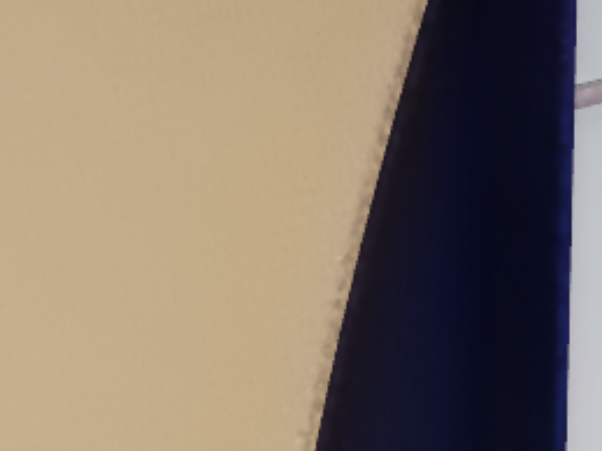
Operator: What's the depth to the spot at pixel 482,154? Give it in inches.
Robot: 14.7 inches
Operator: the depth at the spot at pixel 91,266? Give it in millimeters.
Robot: 285 millimeters
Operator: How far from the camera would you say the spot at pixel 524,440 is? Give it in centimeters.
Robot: 41.0 centimeters
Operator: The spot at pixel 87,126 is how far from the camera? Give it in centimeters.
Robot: 27.5 centimeters
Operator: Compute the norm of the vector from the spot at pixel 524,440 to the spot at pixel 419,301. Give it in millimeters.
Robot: 69 millimeters
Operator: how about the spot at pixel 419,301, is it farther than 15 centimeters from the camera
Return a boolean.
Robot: true
